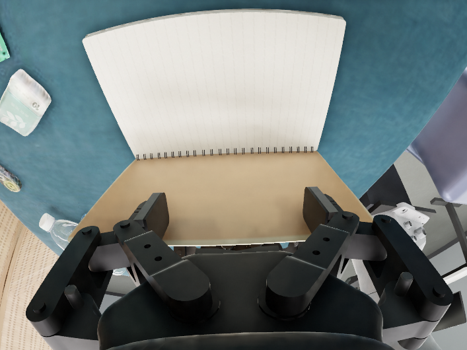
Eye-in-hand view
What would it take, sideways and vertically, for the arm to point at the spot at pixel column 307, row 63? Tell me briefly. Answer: Approximately 6.0 cm right and 9.4 cm up.
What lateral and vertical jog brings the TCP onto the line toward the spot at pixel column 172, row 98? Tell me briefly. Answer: Translate 5.5 cm left and 6.4 cm up.
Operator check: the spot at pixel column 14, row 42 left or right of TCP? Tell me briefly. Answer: Left, judging by the image.
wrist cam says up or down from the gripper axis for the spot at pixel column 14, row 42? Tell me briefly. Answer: Shift up.
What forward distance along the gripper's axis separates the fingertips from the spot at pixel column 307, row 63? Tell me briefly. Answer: I'd say 6.1 cm.
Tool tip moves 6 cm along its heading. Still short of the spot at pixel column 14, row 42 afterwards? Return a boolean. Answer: False
